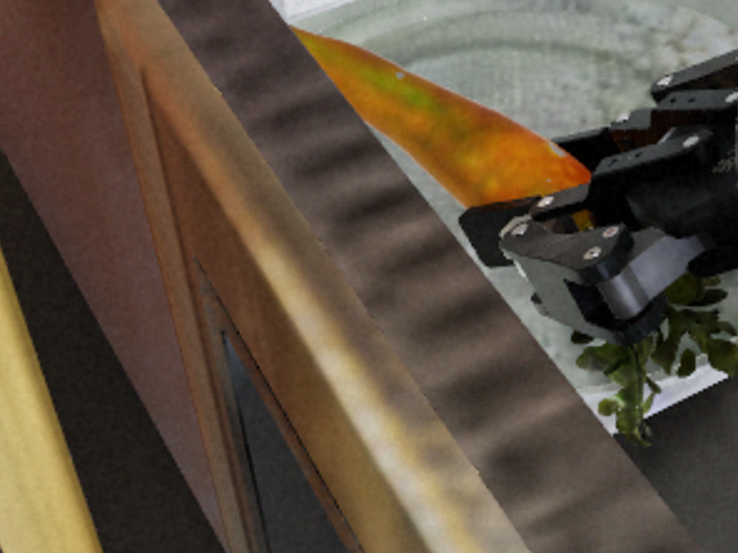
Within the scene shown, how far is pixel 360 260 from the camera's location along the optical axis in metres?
0.242

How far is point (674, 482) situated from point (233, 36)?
317 mm

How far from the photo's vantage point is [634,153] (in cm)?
42.8

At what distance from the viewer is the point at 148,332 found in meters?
0.476

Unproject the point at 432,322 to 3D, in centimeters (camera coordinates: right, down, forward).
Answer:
(1.0, 0.7, 23.1)

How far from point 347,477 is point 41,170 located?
359 mm

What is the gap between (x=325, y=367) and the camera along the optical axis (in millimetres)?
229

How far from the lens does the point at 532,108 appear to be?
61.6cm

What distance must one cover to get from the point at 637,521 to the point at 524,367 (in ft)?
0.105

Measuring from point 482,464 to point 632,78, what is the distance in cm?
44.2

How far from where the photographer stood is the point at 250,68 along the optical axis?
283mm

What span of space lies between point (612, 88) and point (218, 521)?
0.259m

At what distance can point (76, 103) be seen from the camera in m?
0.434

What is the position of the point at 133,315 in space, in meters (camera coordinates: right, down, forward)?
(-0.079, 0.013, 0.491)

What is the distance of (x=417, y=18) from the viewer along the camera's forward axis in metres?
0.664

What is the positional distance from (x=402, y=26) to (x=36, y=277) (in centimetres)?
20.1

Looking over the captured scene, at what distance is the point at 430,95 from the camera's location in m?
0.494

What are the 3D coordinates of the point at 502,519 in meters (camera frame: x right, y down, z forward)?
(0.018, 0.034, 0.203)
